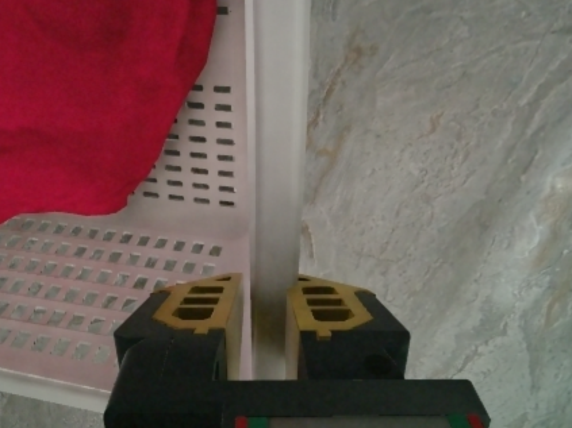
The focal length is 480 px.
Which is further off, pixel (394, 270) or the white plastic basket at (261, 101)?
pixel (394, 270)
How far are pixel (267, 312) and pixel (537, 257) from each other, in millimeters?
159 millimeters
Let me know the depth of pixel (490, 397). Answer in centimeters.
29.4 centimeters
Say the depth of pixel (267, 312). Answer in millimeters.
158 millimeters
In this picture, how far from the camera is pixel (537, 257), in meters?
0.247 meters
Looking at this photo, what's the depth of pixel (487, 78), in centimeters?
21.3 centimeters
